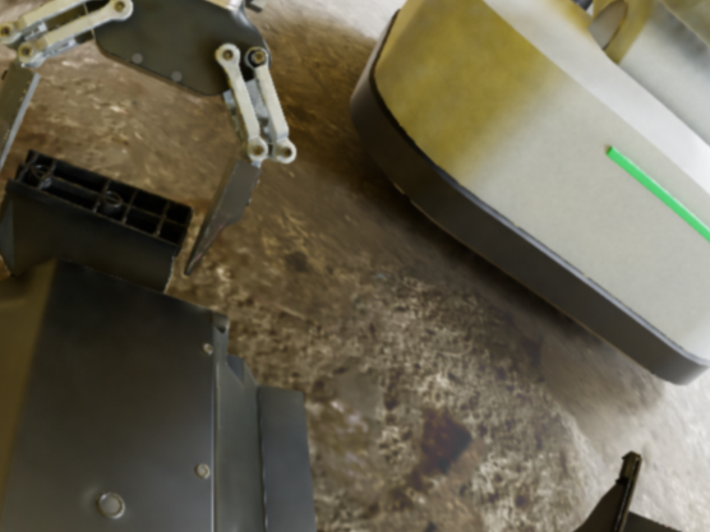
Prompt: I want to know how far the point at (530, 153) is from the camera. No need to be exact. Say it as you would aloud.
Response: Sixty centimetres

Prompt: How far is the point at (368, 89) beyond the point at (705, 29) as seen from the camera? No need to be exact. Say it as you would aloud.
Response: Thirteen centimetres

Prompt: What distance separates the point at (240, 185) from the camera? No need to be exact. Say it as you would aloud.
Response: Thirty centimetres

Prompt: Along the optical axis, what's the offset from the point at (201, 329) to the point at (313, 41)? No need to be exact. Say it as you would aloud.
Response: Sixty-six centimetres

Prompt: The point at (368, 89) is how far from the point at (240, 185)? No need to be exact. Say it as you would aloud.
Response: Forty-three centimetres

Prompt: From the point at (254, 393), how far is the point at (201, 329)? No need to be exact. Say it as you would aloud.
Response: Five centimetres

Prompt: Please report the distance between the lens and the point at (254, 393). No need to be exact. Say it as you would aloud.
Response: Thirty-two centimetres

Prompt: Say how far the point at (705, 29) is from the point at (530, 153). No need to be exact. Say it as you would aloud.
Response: Twenty-two centimetres

